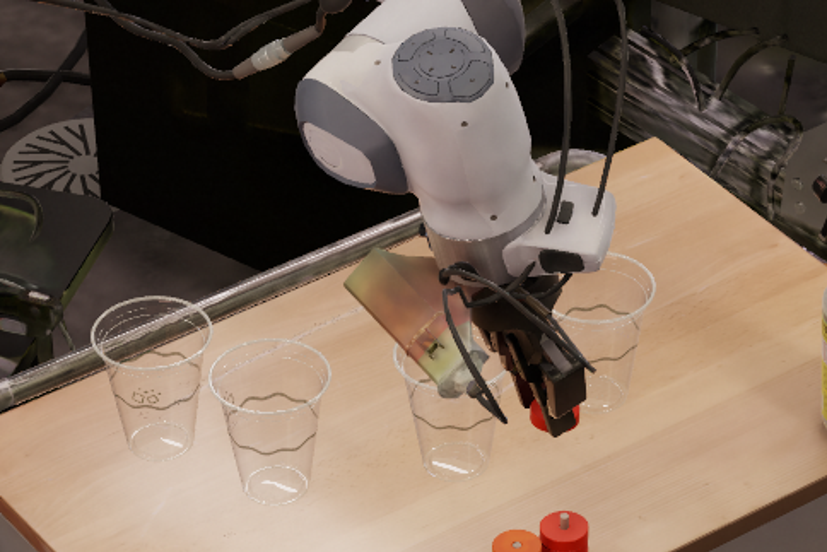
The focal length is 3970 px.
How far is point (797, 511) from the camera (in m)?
3.10
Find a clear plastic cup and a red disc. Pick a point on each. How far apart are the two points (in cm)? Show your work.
Clear plastic cup: pixel (275, 431), depth ≈ 300.6 cm
Red disc: pixel (549, 537), depth ≈ 295.5 cm
Gap across the image ≈ 22.1 cm
Depth gap = 300.6 - 295.5 = 5.1 cm
Distance = √(gap across the image² + depth gap²) = √(22.1² + 5.1²) = 22.7 cm
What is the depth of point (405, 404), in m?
3.17
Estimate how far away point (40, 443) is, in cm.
312.9
